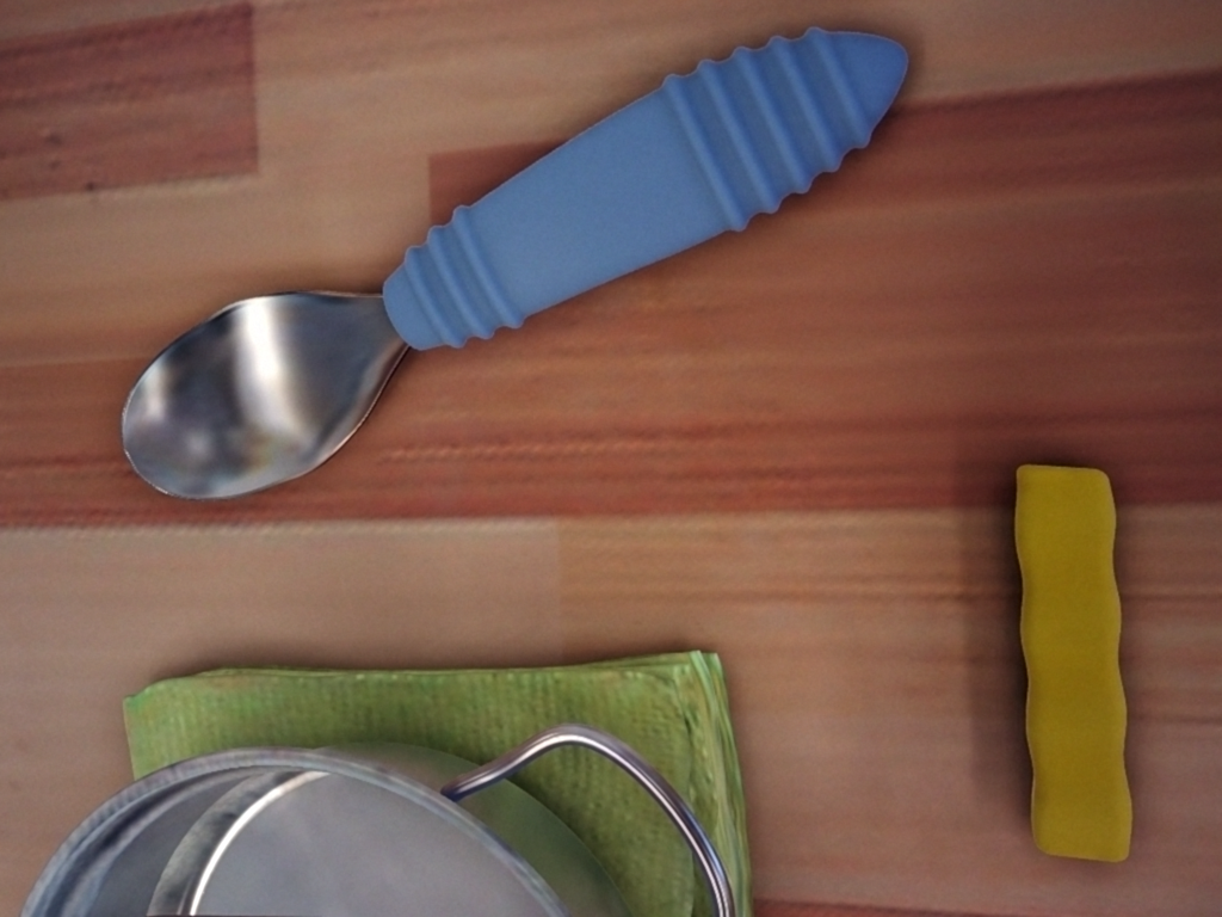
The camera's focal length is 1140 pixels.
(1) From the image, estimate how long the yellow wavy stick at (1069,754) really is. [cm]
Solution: 5.2 cm
